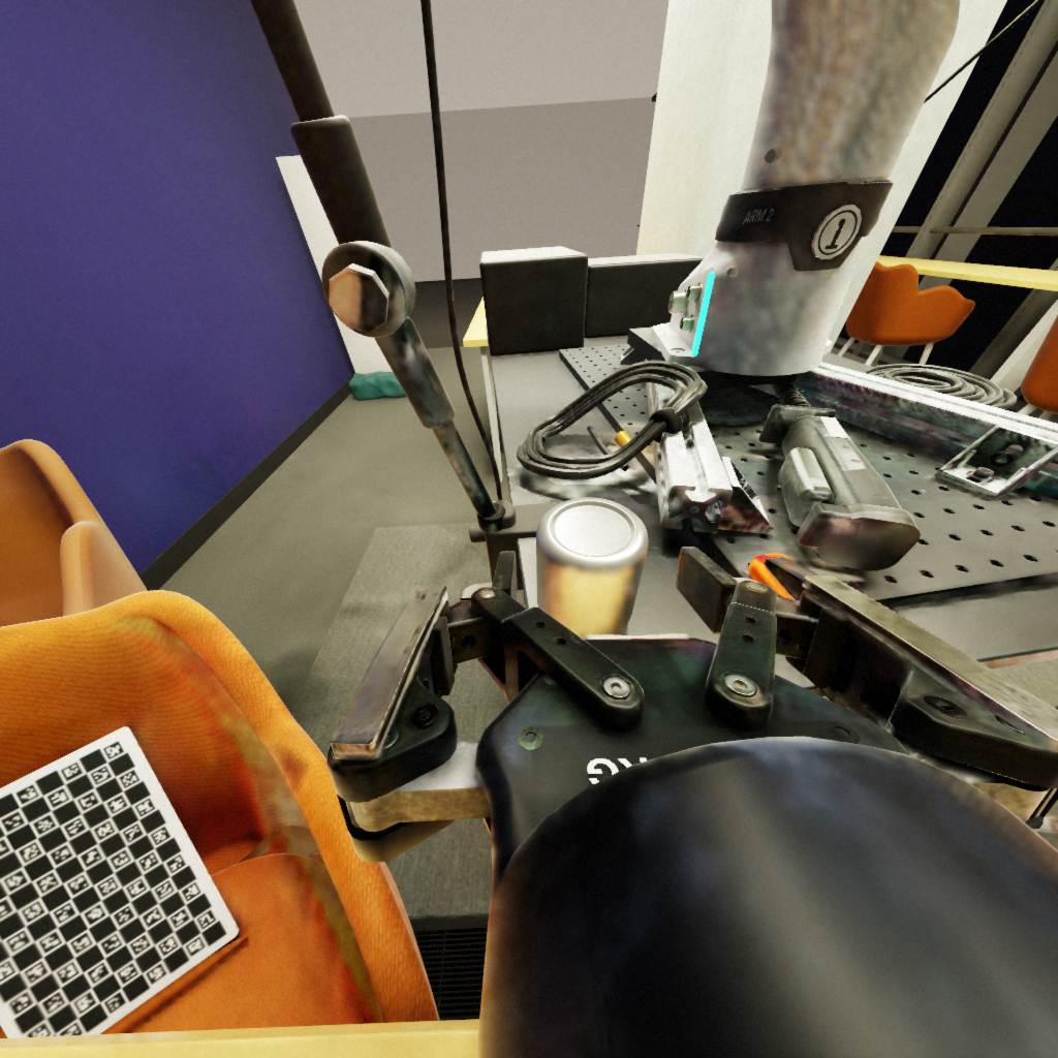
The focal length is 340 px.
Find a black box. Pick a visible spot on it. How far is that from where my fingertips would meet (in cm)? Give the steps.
Where the fingertips would meet: at (596, 559), depth ≈ 17.2 cm
Black box: at (547, 287), depth ≈ 60.9 cm
Forward = object depth - fingertip depth = 60.9 - 17.2 = 43.7 cm
Right of the fingertips ≈ 0.0 cm
Down from the fingertips ≈ -45.0 cm
Distance = √(forward² + right² + down²) = √(43.7² + 0.0² + (-45.0)²) = 62.7 cm
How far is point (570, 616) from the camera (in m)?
0.166
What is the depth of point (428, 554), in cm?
155.1
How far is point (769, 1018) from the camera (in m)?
0.023
